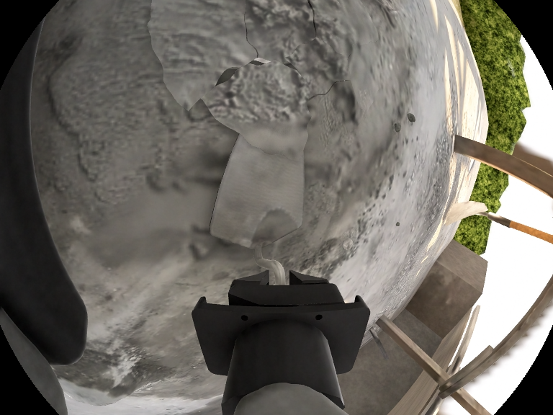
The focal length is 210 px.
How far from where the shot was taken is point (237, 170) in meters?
0.189

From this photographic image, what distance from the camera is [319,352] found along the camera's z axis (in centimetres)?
8.0

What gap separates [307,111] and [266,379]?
0.211 metres

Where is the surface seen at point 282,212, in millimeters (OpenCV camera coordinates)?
(7, 5, 231)

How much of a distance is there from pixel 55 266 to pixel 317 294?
6.72 inches

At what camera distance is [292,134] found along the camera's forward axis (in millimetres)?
197

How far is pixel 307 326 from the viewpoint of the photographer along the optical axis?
97 mm

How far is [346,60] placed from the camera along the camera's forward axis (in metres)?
0.188

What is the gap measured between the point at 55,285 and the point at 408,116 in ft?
1.653

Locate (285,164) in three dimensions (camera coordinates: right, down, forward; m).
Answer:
(0.009, -0.044, 0.211)

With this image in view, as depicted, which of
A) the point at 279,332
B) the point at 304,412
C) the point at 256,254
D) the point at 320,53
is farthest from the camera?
the point at 256,254

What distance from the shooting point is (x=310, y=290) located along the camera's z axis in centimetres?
12.0

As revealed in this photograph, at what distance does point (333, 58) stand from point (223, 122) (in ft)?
0.459

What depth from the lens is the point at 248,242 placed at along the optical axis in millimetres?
224

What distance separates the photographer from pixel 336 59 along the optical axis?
0.181 meters

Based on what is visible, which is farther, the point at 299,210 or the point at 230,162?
the point at 299,210

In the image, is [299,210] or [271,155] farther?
[299,210]
